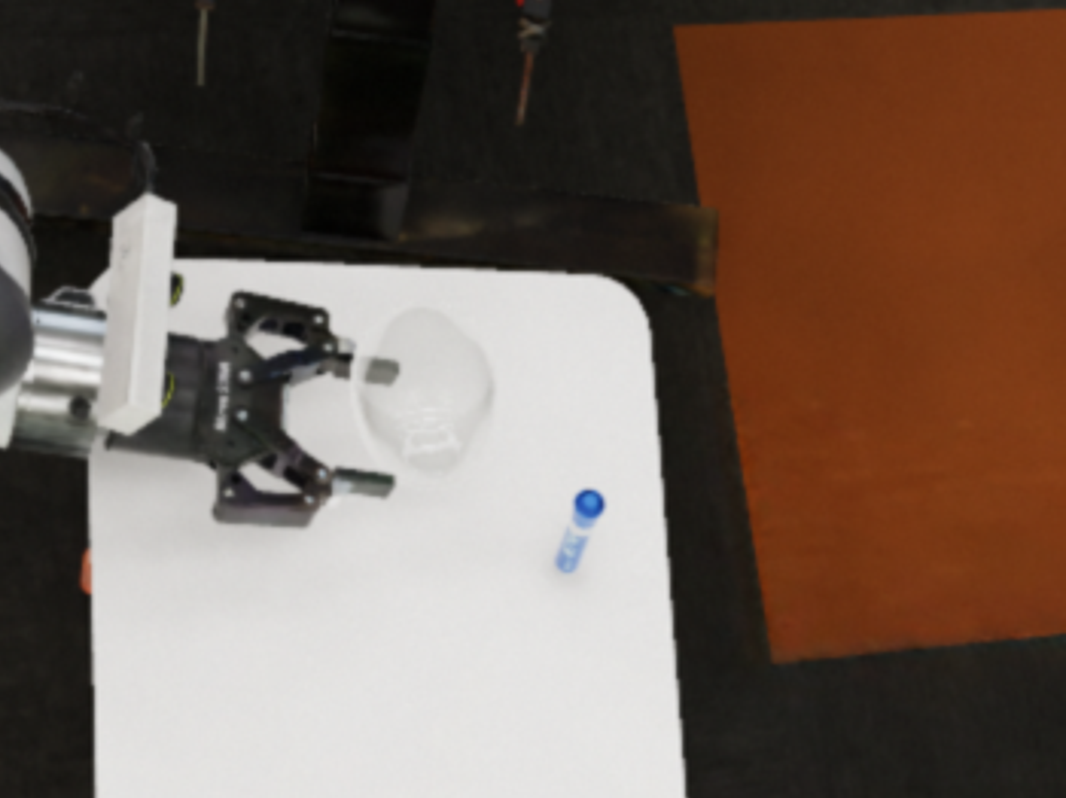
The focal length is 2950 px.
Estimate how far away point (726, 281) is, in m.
2.64
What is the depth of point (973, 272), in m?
2.70
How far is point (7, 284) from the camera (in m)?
1.55
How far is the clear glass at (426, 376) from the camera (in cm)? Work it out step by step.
True span ~ 11.2 cm
Opposite edges: (426, 301), (426, 489)
Span in the image = 489 - 301 = 188 px
Distance = focal length * true span / span in the image = 2950 * 11.2 / 188 = 175.7 cm
